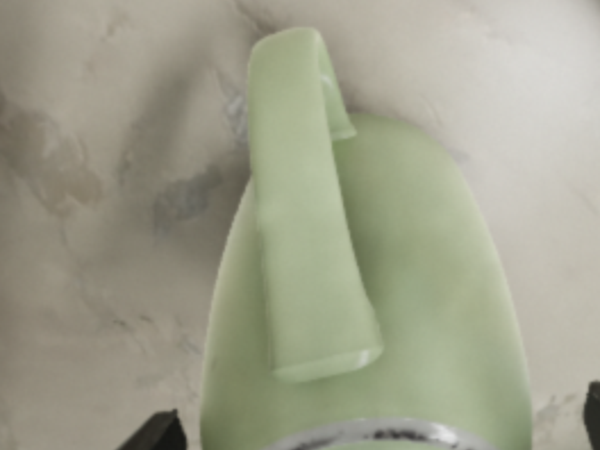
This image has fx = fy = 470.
depth from camera for the light green mug at [357, 294]
about 80 millimeters
Farther one, the spot at pixel [485, 98] or the spot at pixel [435, 264]?
the spot at pixel [485, 98]
How far is the spot at pixel [107, 364] from where the picture was taken?
about 226 millimeters
Which is the more distant of the spot at pixel [303, 421] and the spot at pixel [132, 19]?
the spot at pixel [132, 19]
